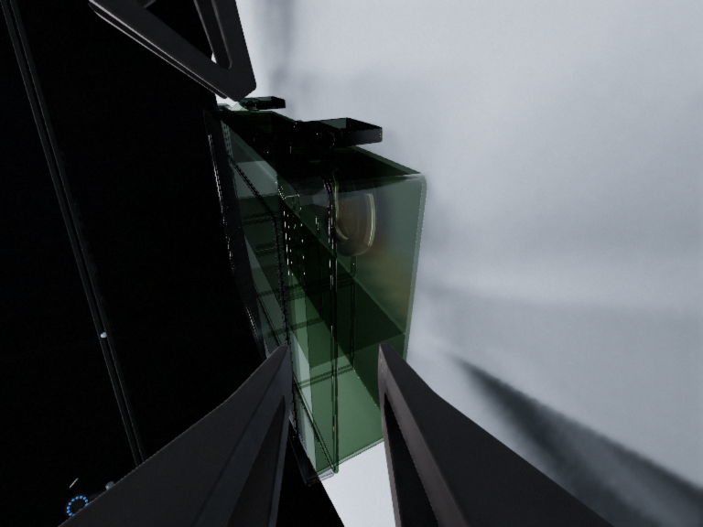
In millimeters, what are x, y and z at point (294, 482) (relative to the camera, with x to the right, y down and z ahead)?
(-230, 880, 1400)

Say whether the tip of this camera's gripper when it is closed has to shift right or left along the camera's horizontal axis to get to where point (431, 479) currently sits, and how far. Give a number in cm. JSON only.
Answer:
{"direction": "right", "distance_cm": 1.8}

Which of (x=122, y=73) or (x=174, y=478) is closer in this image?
(x=174, y=478)

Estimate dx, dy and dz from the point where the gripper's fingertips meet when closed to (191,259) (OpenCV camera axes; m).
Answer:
(-0.548, -0.045, 1.099)

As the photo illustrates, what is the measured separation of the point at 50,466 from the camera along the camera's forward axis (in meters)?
1.194

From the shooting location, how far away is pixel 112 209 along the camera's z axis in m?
1.124

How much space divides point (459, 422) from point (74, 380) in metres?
1.484

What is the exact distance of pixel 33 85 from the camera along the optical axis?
88.5 cm

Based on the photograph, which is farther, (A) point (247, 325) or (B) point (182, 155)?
(A) point (247, 325)

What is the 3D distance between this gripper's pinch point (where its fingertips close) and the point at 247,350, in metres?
1.341

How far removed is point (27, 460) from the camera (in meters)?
1.171

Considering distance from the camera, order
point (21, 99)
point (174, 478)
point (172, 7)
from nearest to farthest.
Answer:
point (174, 478) < point (21, 99) < point (172, 7)

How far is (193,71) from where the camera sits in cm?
17.0

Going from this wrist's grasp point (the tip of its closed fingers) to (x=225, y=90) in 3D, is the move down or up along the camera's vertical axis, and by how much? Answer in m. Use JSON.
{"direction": "up", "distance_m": 0.120}

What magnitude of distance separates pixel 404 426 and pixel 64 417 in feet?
5.039

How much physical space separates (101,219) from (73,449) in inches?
32.22

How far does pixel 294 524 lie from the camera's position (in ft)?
4.014

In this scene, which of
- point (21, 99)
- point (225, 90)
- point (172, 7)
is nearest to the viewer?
point (225, 90)

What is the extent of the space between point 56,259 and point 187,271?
1.263 ft

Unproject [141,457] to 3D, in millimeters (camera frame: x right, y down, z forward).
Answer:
(-648, 597, 1076)

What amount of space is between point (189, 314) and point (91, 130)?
0.650m

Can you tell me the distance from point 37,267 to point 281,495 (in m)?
1.153

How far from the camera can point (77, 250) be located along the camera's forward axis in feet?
3.116

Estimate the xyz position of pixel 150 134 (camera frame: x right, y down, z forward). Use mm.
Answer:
(-647, -414, 1123)

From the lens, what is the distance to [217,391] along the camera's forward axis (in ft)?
4.408

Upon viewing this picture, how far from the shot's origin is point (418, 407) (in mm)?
69

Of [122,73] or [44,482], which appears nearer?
[122,73]
